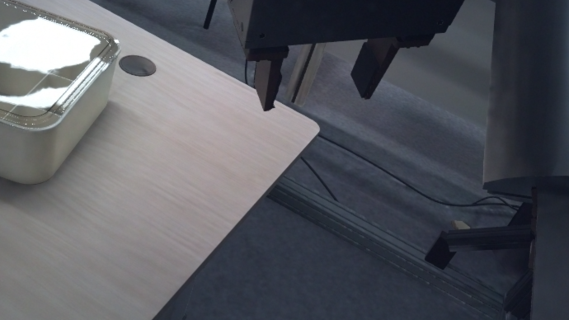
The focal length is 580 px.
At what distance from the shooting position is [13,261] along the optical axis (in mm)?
503

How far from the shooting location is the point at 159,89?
763mm

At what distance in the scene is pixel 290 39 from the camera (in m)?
0.358

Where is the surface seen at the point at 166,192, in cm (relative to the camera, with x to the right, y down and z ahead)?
(-12.6, 3.5, 62.3)

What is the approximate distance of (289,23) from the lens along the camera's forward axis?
34.6 cm

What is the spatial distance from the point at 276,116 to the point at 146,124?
184mm

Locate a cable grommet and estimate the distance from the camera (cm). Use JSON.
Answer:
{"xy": [139, 63], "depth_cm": 79.1}

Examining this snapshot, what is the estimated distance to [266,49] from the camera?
1.193 feet

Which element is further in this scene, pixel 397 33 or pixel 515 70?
pixel 397 33

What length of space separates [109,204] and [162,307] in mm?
132

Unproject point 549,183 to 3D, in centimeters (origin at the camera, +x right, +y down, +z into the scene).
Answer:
(7.1, 0.6, 15.7)

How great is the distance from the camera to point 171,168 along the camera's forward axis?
2.145 ft

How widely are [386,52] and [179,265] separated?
283 mm

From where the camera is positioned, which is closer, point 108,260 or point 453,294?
point 108,260

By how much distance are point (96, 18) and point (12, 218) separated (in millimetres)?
410

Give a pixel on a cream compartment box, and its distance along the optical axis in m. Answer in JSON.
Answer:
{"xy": [14, 163], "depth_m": 0.553}

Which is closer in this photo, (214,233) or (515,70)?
(515,70)

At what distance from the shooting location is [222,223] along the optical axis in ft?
2.008

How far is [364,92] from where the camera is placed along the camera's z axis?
446 millimetres
